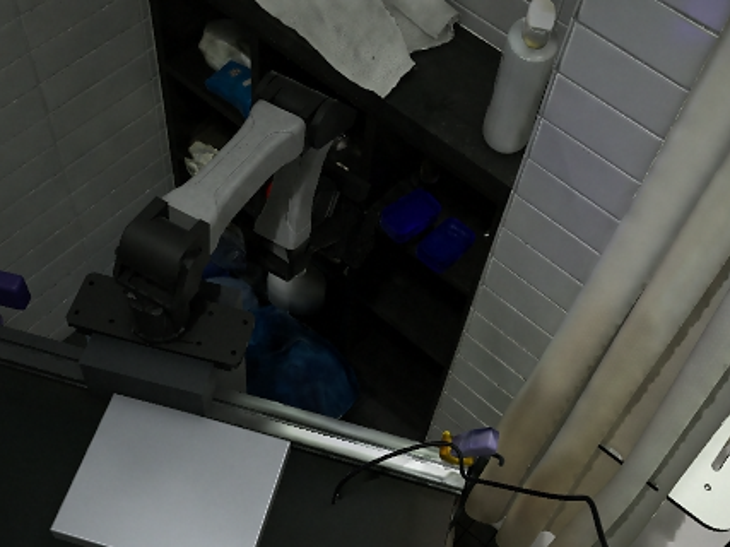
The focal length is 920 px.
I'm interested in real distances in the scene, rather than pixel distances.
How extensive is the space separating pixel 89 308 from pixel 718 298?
782mm

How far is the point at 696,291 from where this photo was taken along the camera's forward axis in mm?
1063

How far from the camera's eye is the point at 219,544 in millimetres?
963

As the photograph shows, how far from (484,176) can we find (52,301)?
1100 mm

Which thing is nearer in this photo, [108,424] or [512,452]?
[108,424]

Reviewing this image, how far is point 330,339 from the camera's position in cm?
207.5

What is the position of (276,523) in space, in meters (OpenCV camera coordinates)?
(-0.097, 0.273, 1.007)

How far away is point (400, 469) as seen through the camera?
1.025 meters

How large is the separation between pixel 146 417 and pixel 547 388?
61.2 cm

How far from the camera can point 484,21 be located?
1423mm

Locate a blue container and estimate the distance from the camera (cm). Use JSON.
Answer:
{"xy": [426, 209], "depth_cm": 162.0}

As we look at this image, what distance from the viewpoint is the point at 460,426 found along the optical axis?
177.4 cm

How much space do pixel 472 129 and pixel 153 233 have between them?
1.910 feet

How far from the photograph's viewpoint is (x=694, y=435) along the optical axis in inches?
54.26

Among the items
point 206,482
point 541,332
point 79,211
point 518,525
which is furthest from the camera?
point 79,211

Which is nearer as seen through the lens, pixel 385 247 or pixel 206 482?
pixel 206 482

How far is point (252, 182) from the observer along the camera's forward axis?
1018mm

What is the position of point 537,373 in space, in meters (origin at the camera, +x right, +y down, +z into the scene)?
(0.257, 0.149, 1.374)
